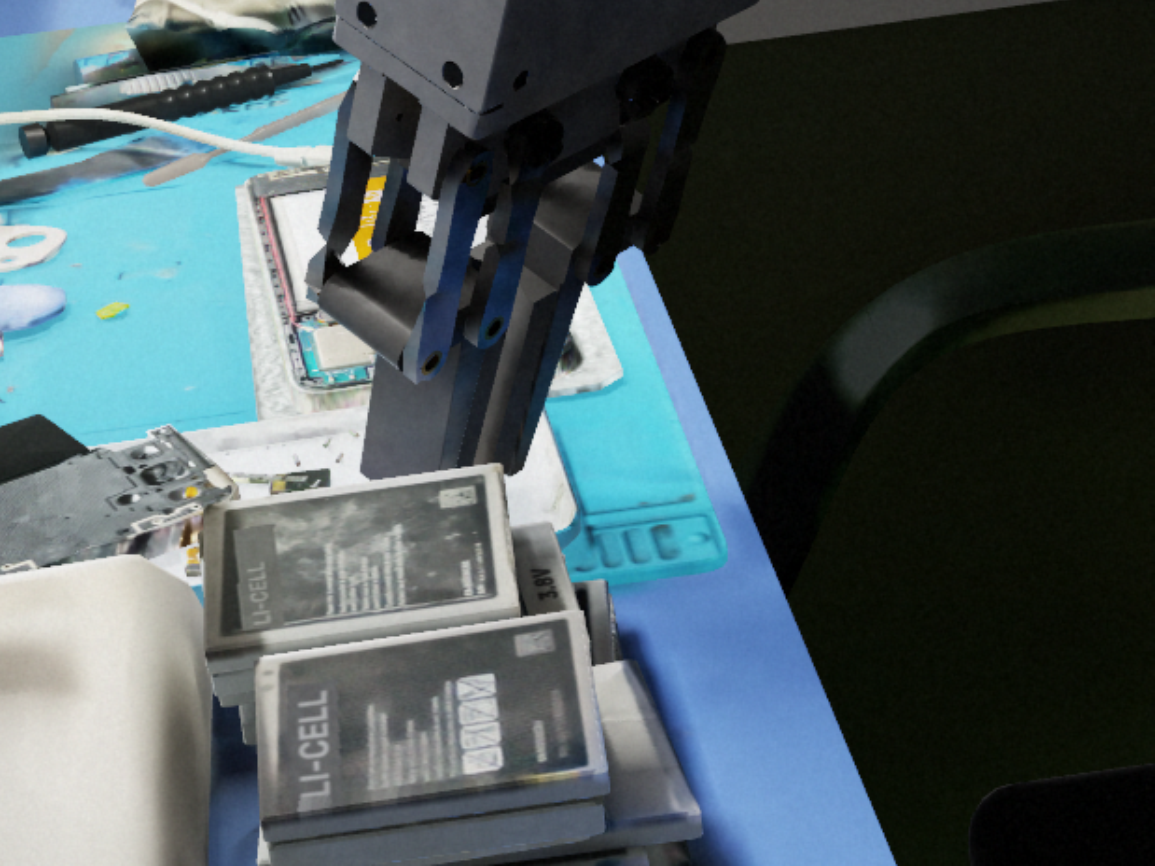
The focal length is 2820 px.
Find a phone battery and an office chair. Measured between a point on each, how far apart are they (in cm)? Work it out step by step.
Phone battery: at (467, 684), depth ~ 50.8 cm
Office chair: at (874, 353), depth ~ 109.0 cm
Offset in the image plane ~ 17.9 cm
Depth offset = 109.0 - 50.8 = 58.2 cm
Straight-line distance = sqrt(offset in the image plane**2 + depth offset**2) = sqrt(17.9**2 + 58.2**2) = 60.9 cm
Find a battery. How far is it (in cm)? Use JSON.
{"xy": [499, 829], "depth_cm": 48.3}
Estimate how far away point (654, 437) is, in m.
0.690
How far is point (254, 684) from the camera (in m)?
0.532
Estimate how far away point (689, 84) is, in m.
0.594
